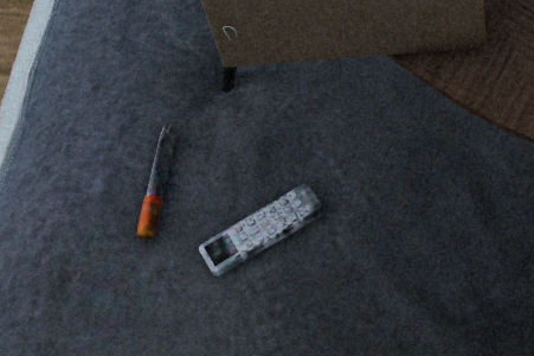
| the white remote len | 0.14 m |
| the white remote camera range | 1.53 m |
